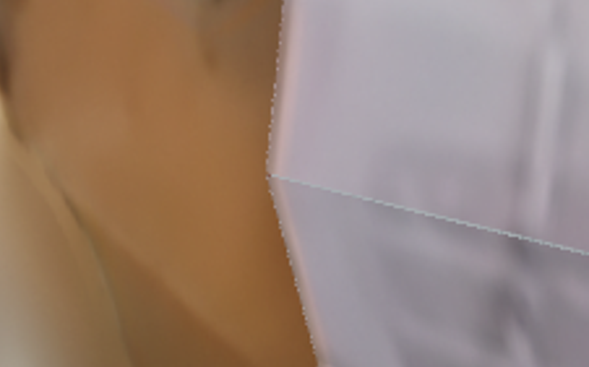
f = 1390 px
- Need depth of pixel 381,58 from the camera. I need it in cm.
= 15.8
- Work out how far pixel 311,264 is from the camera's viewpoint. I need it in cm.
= 17.5
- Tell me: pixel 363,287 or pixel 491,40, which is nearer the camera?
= pixel 491,40
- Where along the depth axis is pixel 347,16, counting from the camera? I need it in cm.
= 16.2
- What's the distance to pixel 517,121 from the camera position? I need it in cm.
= 14.2
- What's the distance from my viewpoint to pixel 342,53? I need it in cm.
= 16.3
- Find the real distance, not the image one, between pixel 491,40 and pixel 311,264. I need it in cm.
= 4.3
